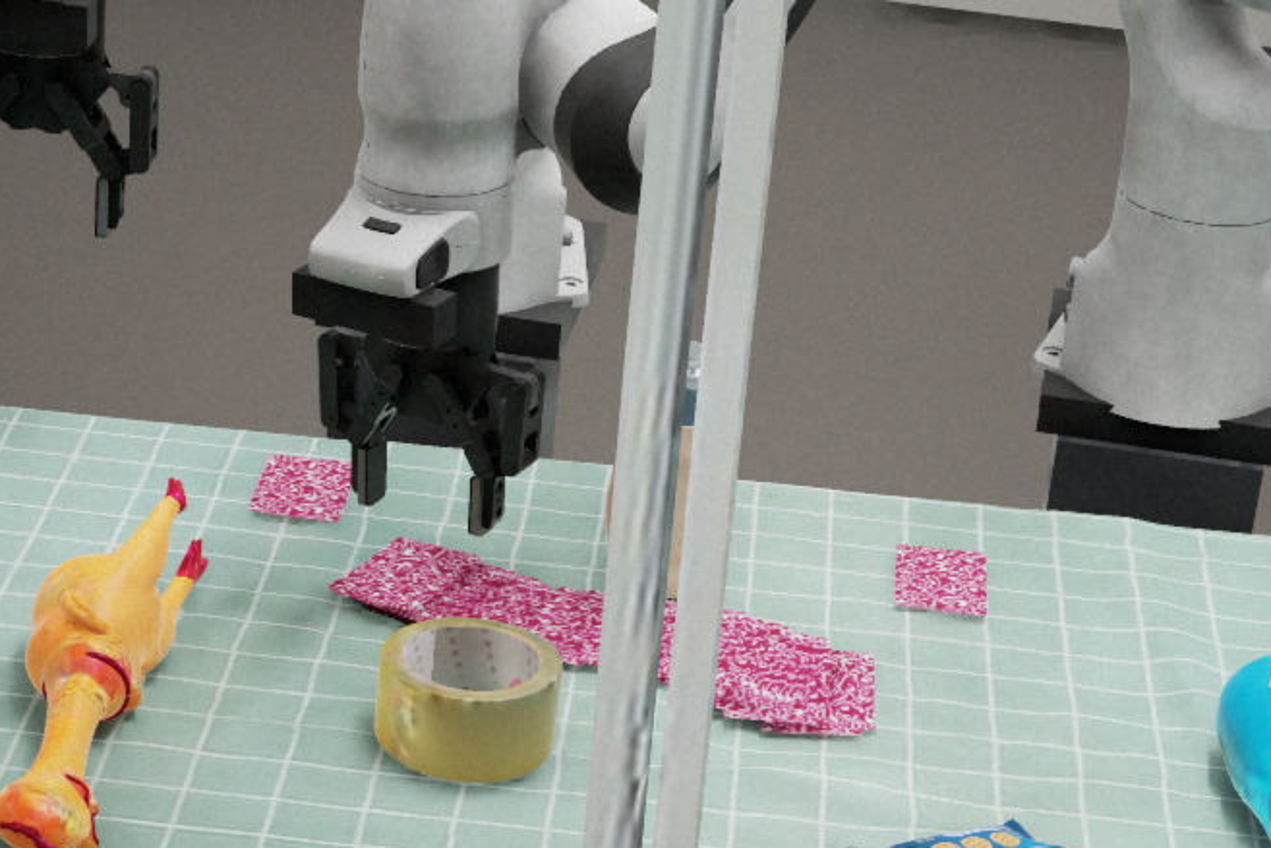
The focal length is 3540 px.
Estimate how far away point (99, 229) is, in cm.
211.2
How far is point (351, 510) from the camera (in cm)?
217.4
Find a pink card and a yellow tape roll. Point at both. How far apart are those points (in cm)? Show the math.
Pink card: at (291, 496), depth ≈ 217.8 cm
Yellow tape roll: at (482, 697), depth ≈ 187.2 cm
Gap in the image plane ≈ 17.9 cm
Depth gap = 217.8 - 187.2 = 30.6 cm
Distance = √(gap in the image plane² + depth gap²) = √(17.9² + 30.6²) = 35.5 cm
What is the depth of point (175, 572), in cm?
207.6
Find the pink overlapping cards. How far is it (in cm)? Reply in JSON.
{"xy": [503, 597], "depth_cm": 208.4}
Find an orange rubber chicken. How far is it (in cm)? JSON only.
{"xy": [82, 616], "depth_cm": 188.5}
